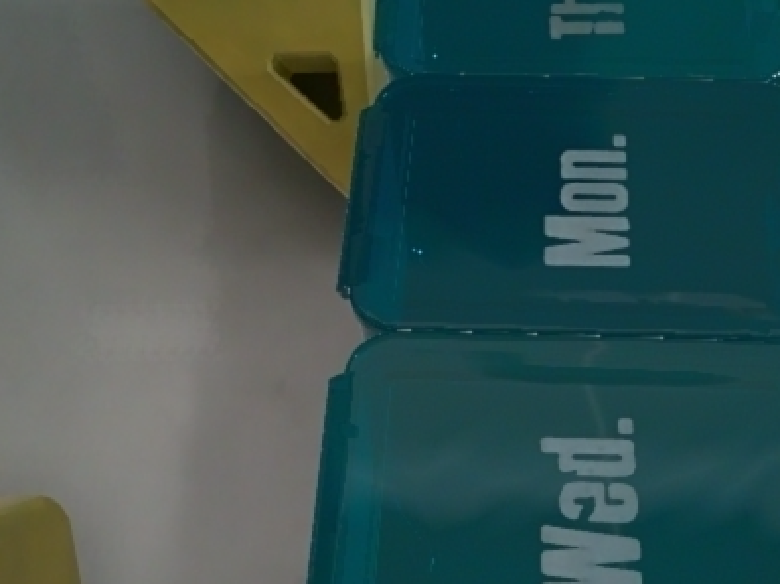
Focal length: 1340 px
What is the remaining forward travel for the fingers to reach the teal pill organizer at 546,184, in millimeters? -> 21 mm ahead.
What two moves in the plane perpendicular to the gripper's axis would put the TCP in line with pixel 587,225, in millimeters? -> Shift 2 mm left and 21 mm up.
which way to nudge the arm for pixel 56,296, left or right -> My answer: left.
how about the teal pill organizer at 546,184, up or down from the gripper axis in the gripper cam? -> Up from the camera's view.
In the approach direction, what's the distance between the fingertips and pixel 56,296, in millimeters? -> Something like 44 mm.
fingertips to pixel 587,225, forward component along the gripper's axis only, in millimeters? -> Approx. 18 mm.
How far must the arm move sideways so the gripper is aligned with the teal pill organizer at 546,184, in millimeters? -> Should be 5 mm left.
